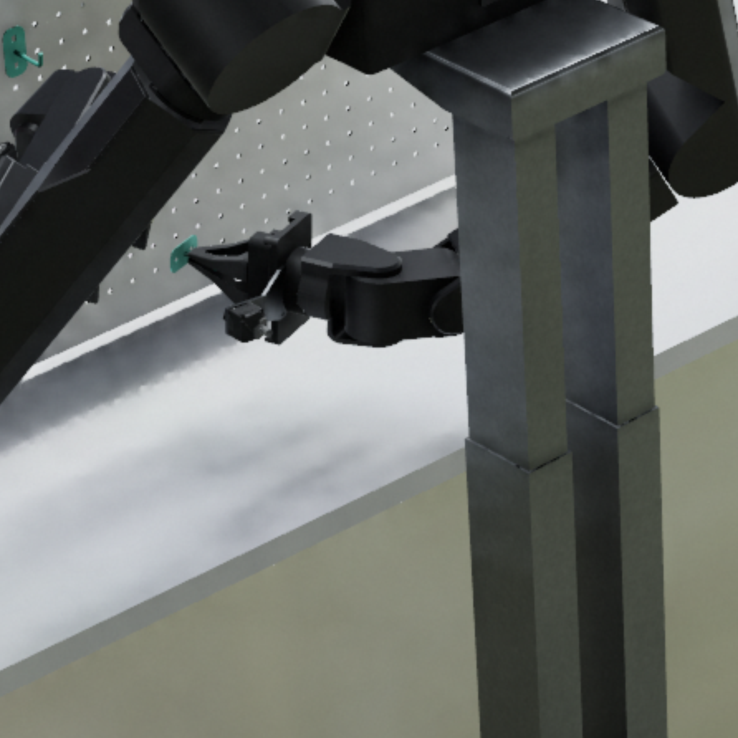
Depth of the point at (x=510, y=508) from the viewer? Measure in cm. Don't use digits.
Three hundred forty-six centimetres
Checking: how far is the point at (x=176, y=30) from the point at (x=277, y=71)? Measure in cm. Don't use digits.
Nine centimetres
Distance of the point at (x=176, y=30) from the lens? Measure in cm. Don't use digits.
Three hundred twenty-two centimetres
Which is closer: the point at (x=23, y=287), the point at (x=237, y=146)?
The point at (x=23, y=287)
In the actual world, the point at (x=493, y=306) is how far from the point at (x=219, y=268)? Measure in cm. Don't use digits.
Forty-nine centimetres
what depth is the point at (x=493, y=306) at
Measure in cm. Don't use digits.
Three hundred thirty-eight centimetres
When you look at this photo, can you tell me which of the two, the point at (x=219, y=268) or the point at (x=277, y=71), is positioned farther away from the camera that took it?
The point at (x=219, y=268)
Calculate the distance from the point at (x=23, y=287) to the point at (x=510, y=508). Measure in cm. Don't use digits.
Forty-two centimetres
